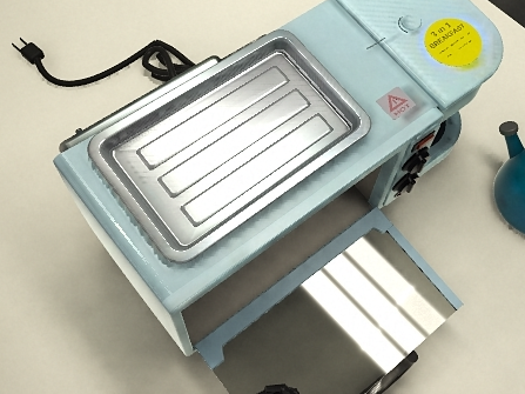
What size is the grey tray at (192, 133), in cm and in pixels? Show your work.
Actual size: about 22.5 cm
Edge pixels: (128, 208), (325, 67)
Size in the image = sqrt((325 - 128)^2 + (208 - 67)^2) = 242 px
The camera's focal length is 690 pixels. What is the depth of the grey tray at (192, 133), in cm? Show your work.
Depth = focal length * actual size / size in the image = 690 * 22.5 / 242 = 64.2 cm
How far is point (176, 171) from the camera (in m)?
0.61
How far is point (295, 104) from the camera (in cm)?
66.0
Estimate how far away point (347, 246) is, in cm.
75.0
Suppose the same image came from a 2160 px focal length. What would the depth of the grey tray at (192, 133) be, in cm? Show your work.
Depth = focal length * actual size / size in the image = 2160 * 22.5 / 242 = 200.8 cm
